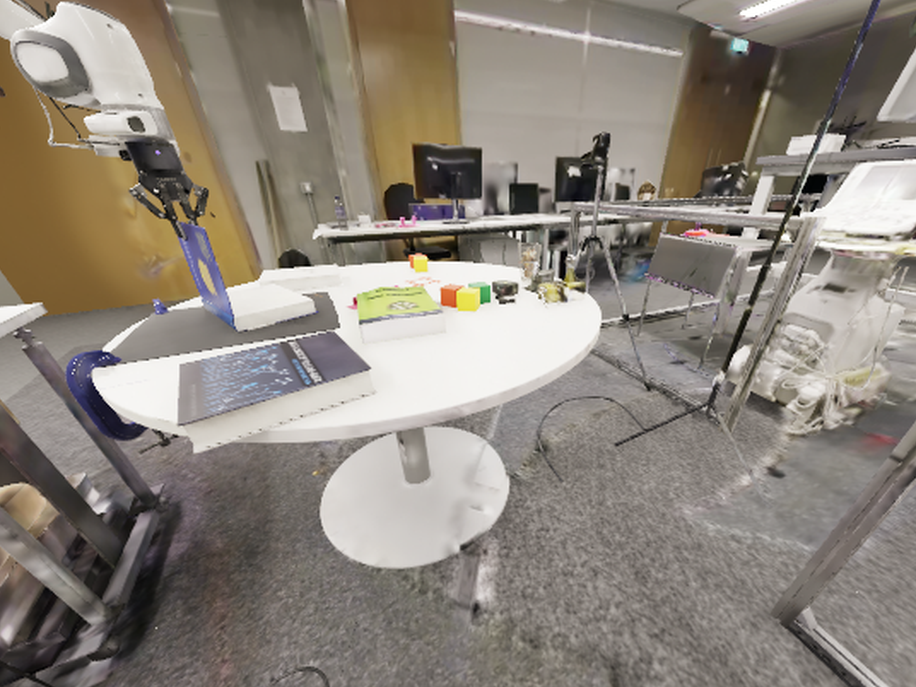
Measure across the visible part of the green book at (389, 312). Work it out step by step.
Real size ≈ 17.6 cm
Edge pixels: (359, 317), (439, 306)
Size in pixels = sqrt((439 - 359)^2 + (317 - 306)^2) = 81 px
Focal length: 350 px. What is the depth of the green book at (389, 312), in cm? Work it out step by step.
Distance = focal length * real size / size in pixels = 350 * 17.6 / 81 = 76.0 cm
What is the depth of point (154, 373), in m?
0.622
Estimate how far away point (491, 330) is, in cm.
78.8
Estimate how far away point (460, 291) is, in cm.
89.4
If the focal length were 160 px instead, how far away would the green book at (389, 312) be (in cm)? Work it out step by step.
Distance = focal length * real size / size in pixels = 160 * 17.6 / 81 = 34.8 cm
